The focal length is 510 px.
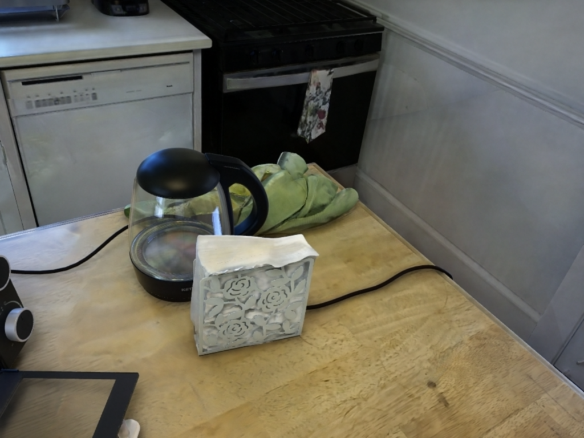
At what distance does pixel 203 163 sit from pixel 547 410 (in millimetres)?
595

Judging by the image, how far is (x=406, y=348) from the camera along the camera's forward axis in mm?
781

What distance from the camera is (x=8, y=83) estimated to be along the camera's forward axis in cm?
155.8

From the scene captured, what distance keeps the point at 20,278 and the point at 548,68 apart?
1.654 meters

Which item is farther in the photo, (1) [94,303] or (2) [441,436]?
(1) [94,303]

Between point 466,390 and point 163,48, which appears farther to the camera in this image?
point 163,48

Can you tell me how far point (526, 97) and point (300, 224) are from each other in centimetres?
120.4

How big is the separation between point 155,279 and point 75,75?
115.4 centimetres

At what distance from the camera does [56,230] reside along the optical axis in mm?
910

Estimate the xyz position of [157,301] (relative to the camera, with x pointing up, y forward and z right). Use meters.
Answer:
(-0.130, 0.802, -0.210)

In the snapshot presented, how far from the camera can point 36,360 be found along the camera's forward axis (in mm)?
694

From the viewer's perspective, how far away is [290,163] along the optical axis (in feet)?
3.365

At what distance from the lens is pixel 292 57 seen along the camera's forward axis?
197.5cm

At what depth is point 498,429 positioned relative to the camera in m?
0.686

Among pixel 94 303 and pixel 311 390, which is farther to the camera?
pixel 94 303

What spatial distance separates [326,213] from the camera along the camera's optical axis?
0.987 m

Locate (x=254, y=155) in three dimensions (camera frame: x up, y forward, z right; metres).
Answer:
(0.265, 2.141, -0.158)
